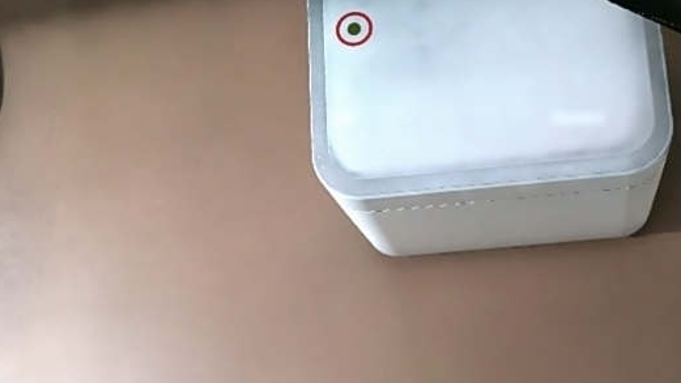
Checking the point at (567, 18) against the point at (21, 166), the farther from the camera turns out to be the point at (21, 166).
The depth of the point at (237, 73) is 67.1 cm.
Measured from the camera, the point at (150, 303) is 64.1 cm away.
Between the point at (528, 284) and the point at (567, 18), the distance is 14.8 cm.
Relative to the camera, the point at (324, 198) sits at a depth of 64.0 cm.
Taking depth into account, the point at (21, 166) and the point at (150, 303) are 10.9 cm apart.
